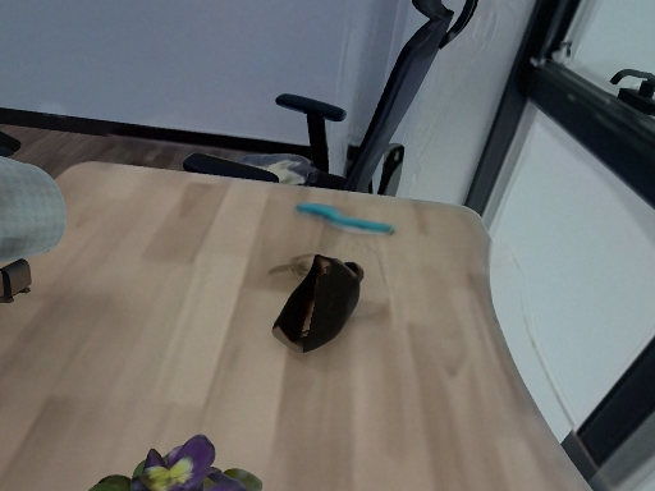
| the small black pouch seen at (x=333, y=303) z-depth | 51.9 centimeters |
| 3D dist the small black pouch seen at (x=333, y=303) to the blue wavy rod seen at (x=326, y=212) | 29.9 centimeters |
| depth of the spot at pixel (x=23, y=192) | 45.8 centimeters |
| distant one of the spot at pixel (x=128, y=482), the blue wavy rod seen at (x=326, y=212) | The blue wavy rod seen at (x=326, y=212) |
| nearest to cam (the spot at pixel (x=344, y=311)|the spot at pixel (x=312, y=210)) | The spot at pixel (x=344, y=311) |
